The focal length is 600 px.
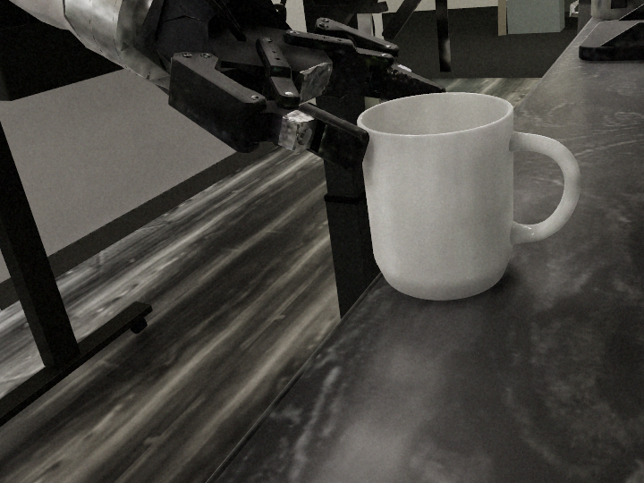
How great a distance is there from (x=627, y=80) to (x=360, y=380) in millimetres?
543

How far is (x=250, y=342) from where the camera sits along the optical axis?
1.82 m

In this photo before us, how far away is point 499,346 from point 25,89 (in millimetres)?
910

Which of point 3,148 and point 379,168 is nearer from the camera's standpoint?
point 379,168

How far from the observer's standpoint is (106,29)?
0.35 meters

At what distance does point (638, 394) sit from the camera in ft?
0.77

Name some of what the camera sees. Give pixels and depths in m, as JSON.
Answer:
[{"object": "white mug", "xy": [440, 233], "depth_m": 0.285}]

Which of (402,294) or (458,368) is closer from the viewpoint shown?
(458,368)

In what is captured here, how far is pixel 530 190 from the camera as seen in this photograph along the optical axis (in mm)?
414

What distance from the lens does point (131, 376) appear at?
1.76m

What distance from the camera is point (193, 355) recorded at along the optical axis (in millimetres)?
1805

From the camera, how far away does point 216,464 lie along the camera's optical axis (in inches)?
55.88

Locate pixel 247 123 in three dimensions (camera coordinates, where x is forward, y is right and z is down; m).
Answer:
(0.278, -0.034, -0.055)

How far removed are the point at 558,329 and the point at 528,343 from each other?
0.060 feet

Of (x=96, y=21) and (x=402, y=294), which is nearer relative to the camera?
(x=402, y=294)

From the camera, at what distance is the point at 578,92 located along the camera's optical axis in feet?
2.03

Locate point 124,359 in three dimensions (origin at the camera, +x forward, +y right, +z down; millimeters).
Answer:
(1839, -579, 344)
